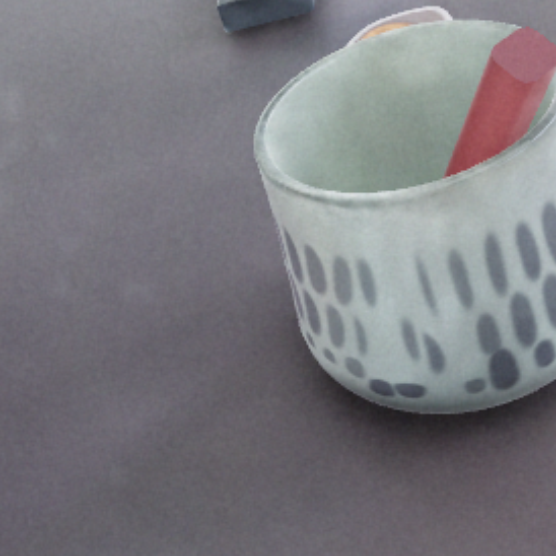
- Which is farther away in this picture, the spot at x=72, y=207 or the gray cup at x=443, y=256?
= spot at x=72, y=207
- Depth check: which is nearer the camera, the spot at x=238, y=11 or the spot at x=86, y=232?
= spot at x=86, y=232
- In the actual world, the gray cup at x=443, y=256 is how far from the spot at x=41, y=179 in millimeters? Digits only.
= 298
